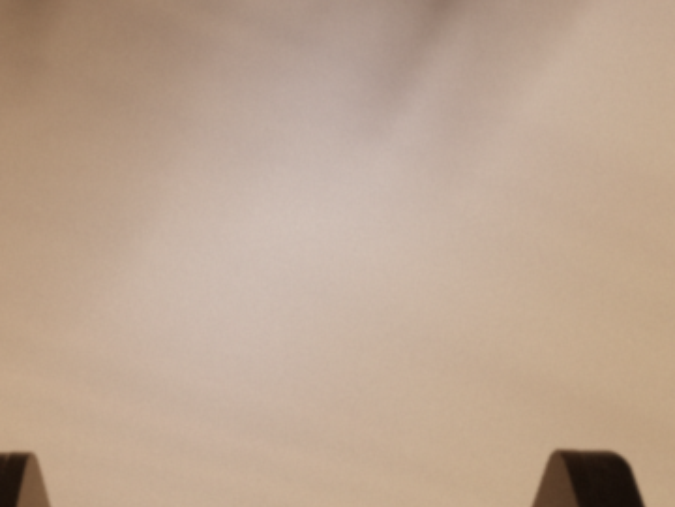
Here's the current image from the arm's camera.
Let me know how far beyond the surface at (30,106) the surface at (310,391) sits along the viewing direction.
Around 1.4 inches.
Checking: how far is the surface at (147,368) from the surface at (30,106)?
Around 2.1 inches.
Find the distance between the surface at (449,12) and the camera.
Around 5.7 inches.
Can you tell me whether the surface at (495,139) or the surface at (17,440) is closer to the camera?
The surface at (495,139).
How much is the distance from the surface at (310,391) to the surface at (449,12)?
Around 2.9 inches.
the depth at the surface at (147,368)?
Around 6.9 inches.
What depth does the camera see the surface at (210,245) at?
Around 6.4 inches.
